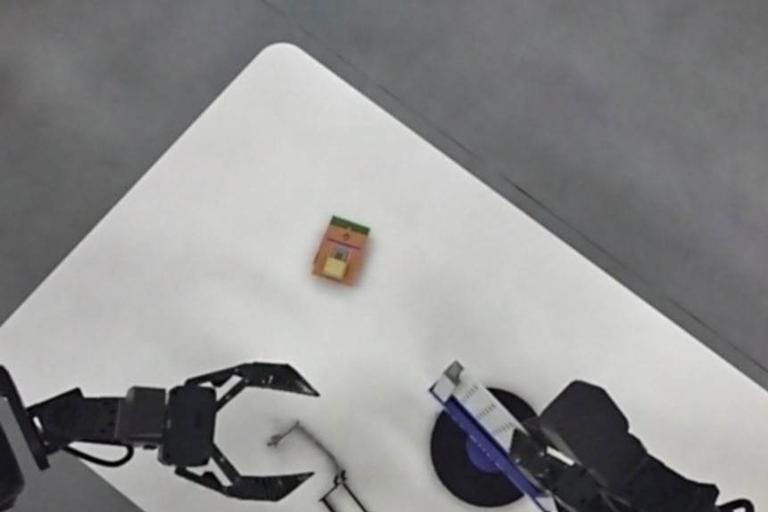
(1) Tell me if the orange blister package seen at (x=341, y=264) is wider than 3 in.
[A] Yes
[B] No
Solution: B
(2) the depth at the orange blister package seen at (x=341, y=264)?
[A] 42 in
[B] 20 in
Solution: A
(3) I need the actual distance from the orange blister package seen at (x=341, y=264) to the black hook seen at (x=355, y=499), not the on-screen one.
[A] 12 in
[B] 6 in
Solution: A
